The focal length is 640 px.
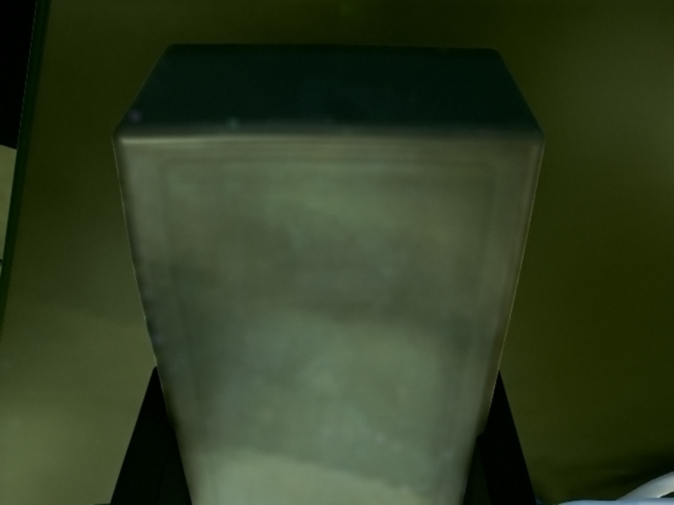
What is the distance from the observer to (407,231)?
0.080m

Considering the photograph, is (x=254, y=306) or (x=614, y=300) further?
(x=614, y=300)

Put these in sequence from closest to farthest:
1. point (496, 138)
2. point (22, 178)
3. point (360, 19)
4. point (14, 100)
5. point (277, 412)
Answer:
point (496, 138) → point (277, 412) → point (360, 19) → point (22, 178) → point (14, 100)

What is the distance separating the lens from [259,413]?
10.1cm

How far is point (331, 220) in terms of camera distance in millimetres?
79

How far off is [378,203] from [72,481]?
21.9 centimetres

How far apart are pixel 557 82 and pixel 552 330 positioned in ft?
0.272

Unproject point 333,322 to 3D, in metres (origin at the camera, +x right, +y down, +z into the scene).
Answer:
(-0.001, 0.010, 0.089)

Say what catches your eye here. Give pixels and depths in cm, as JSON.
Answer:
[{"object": "gray block", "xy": [363, 181], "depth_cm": 7.6}]

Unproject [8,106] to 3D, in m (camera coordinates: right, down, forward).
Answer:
(-0.408, -0.182, 0.800)

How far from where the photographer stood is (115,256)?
0.183 metres

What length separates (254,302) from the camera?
0.087 meters

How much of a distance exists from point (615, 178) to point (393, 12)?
0.075m

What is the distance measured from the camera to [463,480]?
0.109 m

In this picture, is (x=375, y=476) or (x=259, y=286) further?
(x=375, y=476)

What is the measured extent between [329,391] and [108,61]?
0.325 feet

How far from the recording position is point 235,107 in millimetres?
76

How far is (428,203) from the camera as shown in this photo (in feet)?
0.254
